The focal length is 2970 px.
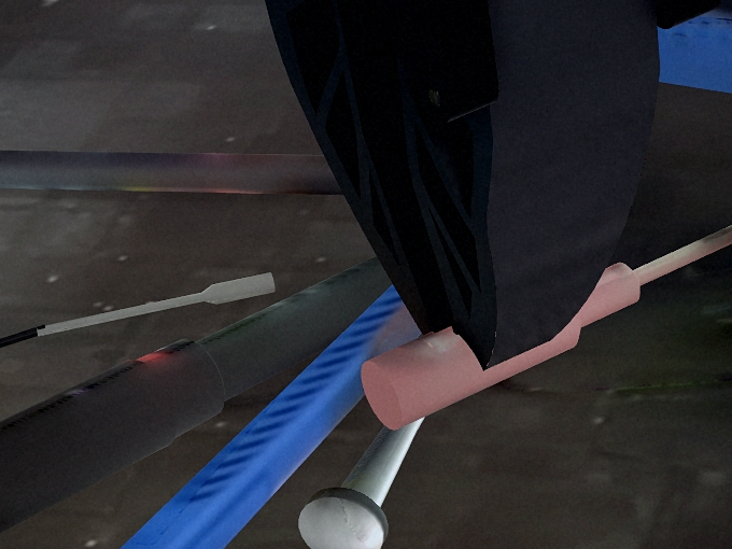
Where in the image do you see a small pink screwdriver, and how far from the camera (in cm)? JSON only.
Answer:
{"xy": [453, 366], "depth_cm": 39.4}

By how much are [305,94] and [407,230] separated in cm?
2.3

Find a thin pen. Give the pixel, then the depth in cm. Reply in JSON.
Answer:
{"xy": [150, 176], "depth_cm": 61.1}

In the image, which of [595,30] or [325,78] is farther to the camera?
[325,78]

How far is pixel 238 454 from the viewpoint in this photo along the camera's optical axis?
0.51 metres

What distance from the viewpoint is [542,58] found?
35.0 cm

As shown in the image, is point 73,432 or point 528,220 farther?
point 73,432

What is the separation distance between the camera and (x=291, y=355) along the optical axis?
0.54 meters

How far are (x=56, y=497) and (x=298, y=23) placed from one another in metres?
0.15

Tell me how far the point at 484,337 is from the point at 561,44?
51 mm

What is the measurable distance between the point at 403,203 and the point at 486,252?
0.02 metres

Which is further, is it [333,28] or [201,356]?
[201,356]

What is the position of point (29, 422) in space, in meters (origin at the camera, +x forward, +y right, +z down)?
(0.512, -0.058, 0.025)

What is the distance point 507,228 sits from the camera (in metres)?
0.36

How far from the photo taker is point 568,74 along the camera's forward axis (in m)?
0.35

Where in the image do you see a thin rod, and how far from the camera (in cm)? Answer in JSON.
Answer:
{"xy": [223, 294], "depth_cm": 57.0}

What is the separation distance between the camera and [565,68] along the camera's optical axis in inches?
13.90

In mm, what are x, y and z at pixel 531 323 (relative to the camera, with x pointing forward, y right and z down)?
(386, 21, 6)

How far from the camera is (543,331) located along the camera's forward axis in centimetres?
39.2

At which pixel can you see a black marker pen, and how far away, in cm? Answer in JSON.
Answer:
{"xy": [225, 353], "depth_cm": 53.3}

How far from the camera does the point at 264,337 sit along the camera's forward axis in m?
0.54

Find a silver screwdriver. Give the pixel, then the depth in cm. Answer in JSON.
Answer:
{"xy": [347, 521], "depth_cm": 48.9}
